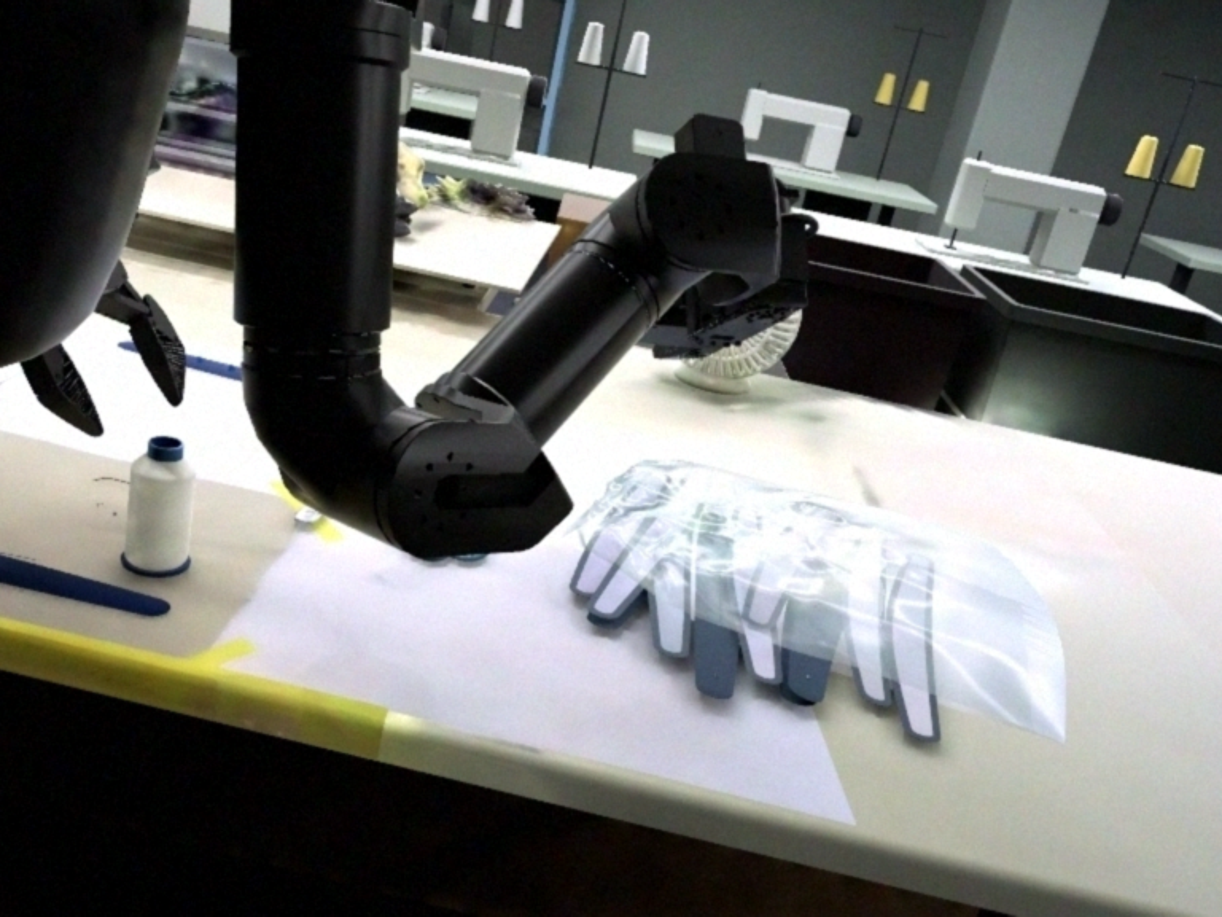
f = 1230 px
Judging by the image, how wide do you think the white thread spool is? Roughly 5.2 centimeters.
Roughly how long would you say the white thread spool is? Roughly 11.8 centimeters.
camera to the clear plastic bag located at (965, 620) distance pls Roughly 118.7 centimeters.
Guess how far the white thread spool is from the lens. Roughly 102.6 centimeters.
